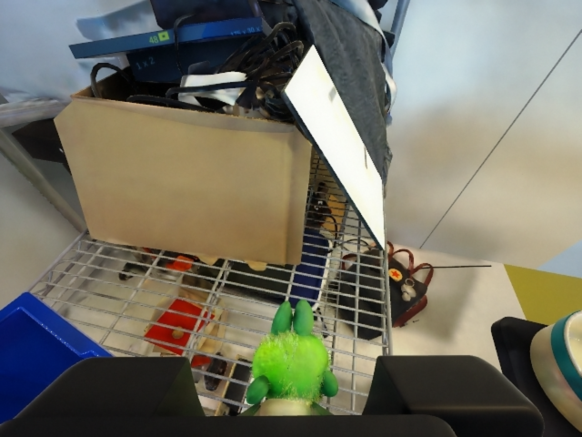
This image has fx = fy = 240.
Find out if the dark backpack at column 399, row 283 is farther than 0.73 m from the camera Yes.
Find out if the cardboard box at column 133, row 186 is farther than 0.2 m from the camera Yes.
Find out if the white board at column 315, row 117 is farther than 0.2 m from the camera Yes.
Find out if the green plush toy at column 292, row 365 is farther than 0.3 m from the camera No.
Find out if pixel column 20, row 177 is farther than 2 m from the camera No.
Find out if pixel column 417, row 320 is farther than 2.4 m from the camera No.
